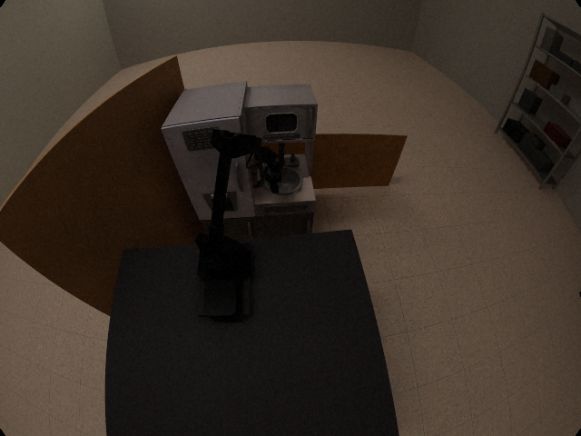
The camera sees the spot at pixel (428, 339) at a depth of 1043mm.
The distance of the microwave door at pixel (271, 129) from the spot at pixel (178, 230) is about 647mm.
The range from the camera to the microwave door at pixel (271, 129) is 857mm.
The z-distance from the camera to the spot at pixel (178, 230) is 1095mm.
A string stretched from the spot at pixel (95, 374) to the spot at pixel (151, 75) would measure 1499mm.
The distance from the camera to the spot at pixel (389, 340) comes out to 1060mm.
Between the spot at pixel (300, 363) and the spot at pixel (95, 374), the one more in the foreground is the spot at pixel (300, 363).
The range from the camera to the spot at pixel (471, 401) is 794mm.
